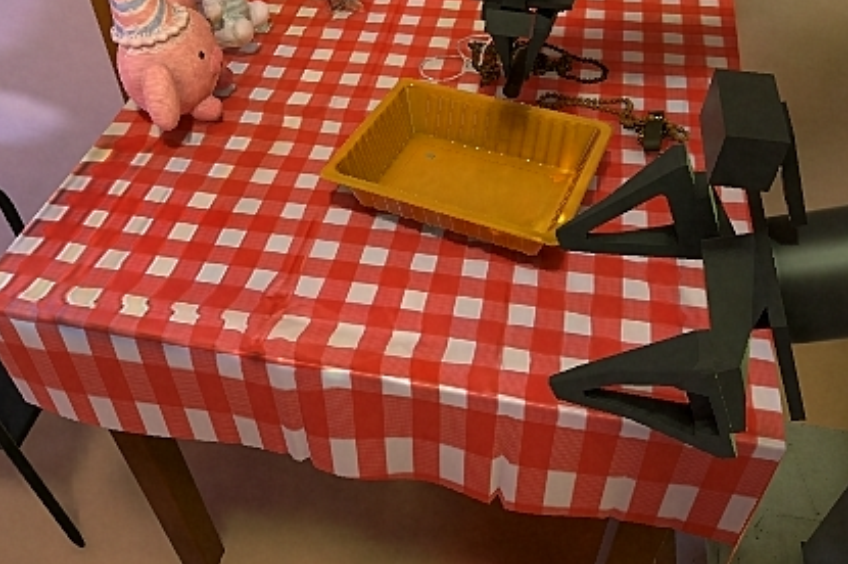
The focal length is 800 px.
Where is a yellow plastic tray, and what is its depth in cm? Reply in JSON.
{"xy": [511, 186], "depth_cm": 88.8}
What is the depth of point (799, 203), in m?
0.31
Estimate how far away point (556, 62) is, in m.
1.06
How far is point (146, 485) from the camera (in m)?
1.11
